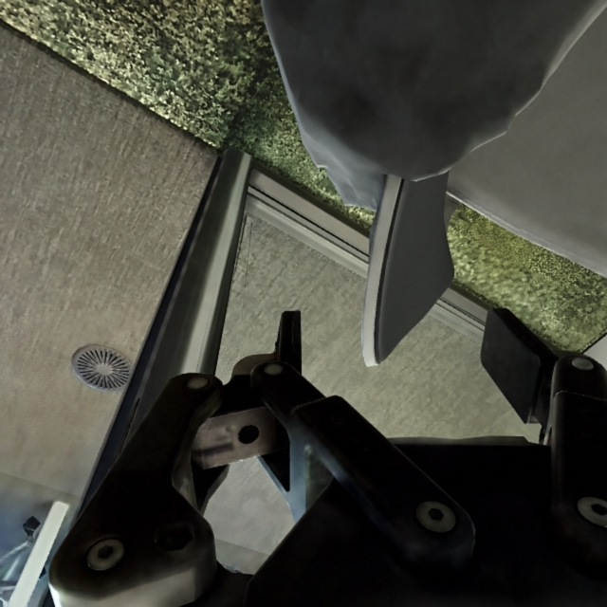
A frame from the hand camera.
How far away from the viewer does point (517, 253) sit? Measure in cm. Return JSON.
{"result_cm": 149}
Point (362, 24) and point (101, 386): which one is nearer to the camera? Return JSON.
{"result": "point (362, 24)"}
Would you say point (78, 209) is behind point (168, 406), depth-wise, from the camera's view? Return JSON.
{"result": true}
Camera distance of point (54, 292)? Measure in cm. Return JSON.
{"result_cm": 153}
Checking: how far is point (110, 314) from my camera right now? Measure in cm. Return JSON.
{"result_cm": 158}
